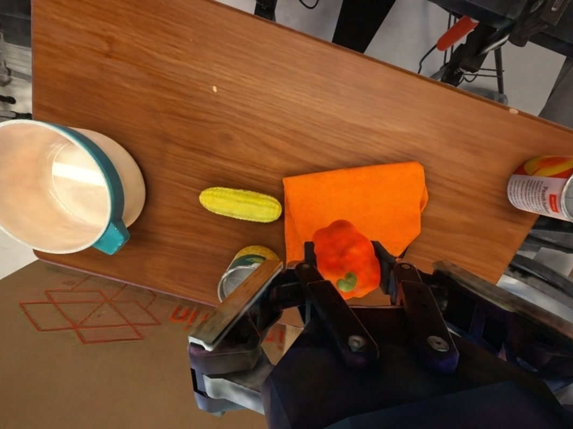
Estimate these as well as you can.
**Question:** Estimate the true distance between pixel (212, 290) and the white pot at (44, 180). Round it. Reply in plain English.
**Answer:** Roughly 23 centimetres.

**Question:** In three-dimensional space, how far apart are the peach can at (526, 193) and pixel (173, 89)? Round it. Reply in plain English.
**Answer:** About 40 centimetres apart.

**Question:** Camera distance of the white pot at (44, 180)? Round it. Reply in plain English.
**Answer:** Its depth is about 27 centimetres.

